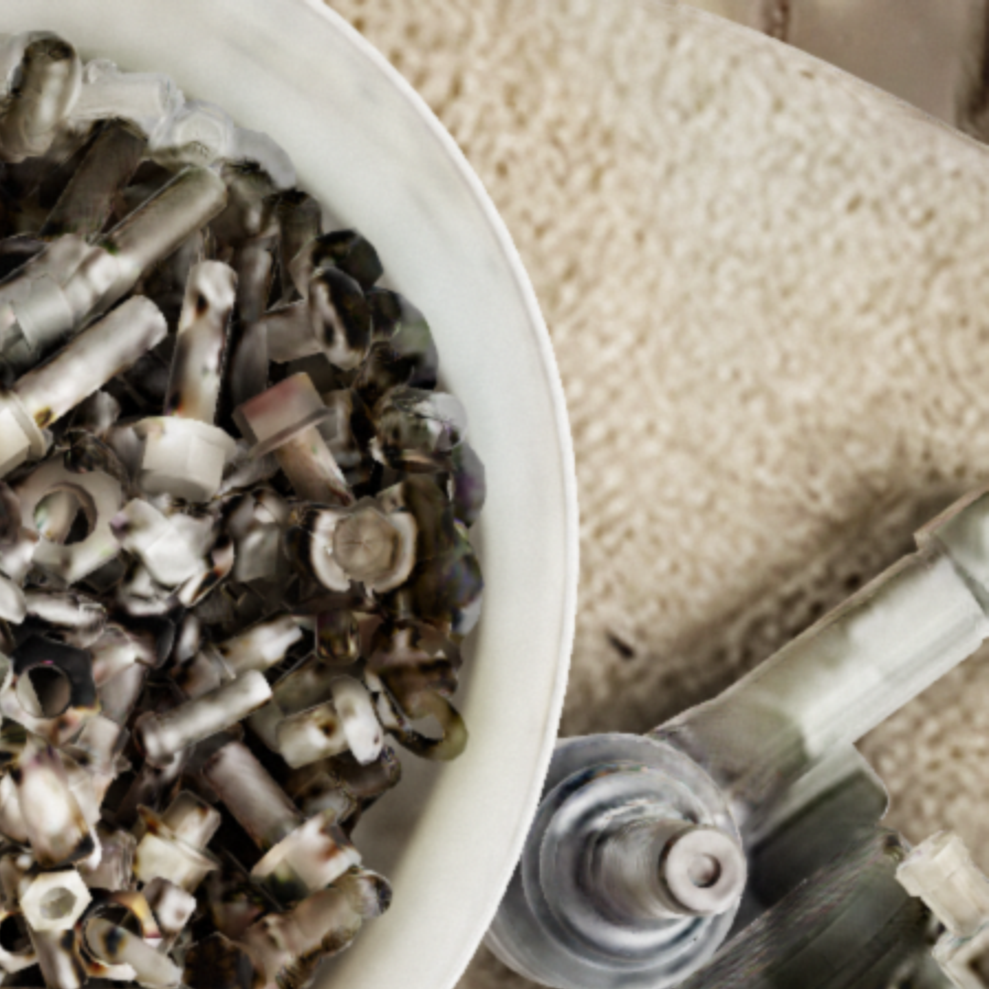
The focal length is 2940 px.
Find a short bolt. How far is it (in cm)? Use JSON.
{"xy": [342, 727], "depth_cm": 36.1}
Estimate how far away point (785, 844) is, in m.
0.411
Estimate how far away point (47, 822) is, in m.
0.344
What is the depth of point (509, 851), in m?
0.332
